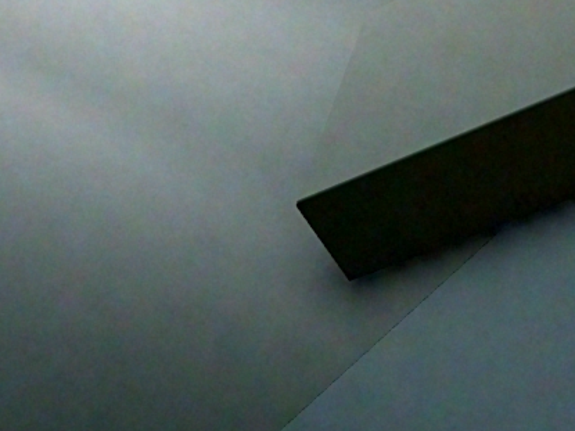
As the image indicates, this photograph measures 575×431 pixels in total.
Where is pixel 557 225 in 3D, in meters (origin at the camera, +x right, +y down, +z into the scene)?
(0.068, 0.002, 0.342)

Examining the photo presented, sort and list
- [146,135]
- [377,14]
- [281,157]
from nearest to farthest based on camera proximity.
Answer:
[377,14] < [281,157] < [146,135]

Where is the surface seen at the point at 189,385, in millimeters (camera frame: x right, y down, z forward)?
(-27, 48, 384)

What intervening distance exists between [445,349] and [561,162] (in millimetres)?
57

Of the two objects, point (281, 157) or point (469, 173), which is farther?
point (281, 157)

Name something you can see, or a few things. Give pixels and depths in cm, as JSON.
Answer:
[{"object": "small dark box", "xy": [419, 139], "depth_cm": 35.3}]

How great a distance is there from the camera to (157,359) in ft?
1.339

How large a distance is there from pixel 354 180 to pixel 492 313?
0.180ft

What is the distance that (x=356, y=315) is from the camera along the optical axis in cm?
36.3

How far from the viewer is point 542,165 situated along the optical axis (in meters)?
0.342

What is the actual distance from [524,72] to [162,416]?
0.446ft

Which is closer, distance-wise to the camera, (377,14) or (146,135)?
(377,14)

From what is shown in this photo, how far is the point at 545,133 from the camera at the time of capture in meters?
0.337

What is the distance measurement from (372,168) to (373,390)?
0.197 feet

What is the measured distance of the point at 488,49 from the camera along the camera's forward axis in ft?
1.226

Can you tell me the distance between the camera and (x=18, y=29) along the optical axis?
881 mm

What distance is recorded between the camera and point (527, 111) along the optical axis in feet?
1.096

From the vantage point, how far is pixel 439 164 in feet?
1.144
